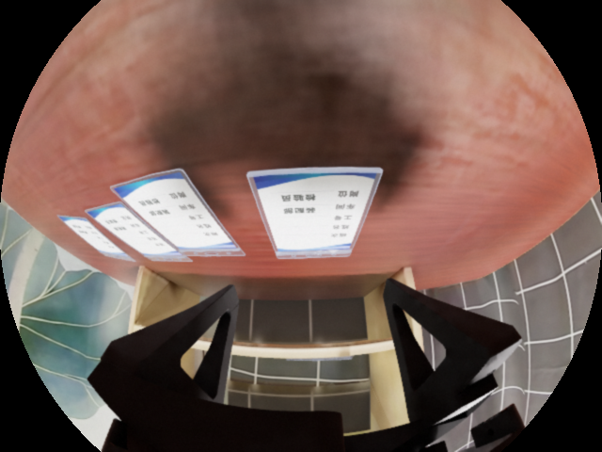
Operator: Is point (151, 205) set back farther from the camera than point (245, 96)?
A: No B: Yes
Robot: B: Yes
Operator: Give the 3D distance separating point (292, 75) and point (222, 130).
A: 0.9 inches B: 1.5 inches
Robot: B: 1.5 inches
Operator: Is point (198, 290) less than 30 inches out from the lens?
A: No B: Yes
Robot: B: Yes
Operator: Less than 5 inches from the camera: is that where point (292, 75) is?
A: No B: Yes
Robot: B: Yes
Operator: Need the farther of point (222, 130) and point (235, 184) from the camera.
A: point (235, 184) B: point (222, 130)
Robot: A: point (235, 184)
